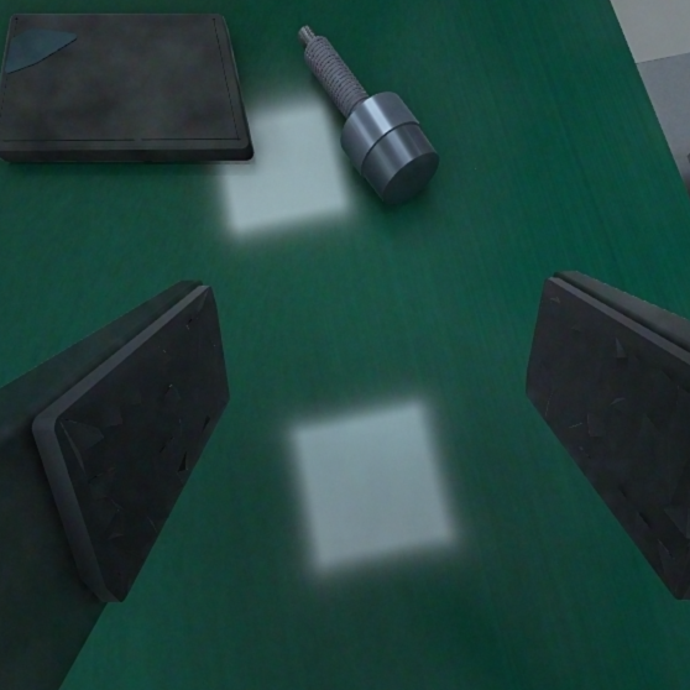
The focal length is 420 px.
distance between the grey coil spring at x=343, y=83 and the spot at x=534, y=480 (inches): 7
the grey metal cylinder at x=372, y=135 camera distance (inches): 7
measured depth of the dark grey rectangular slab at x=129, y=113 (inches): 8
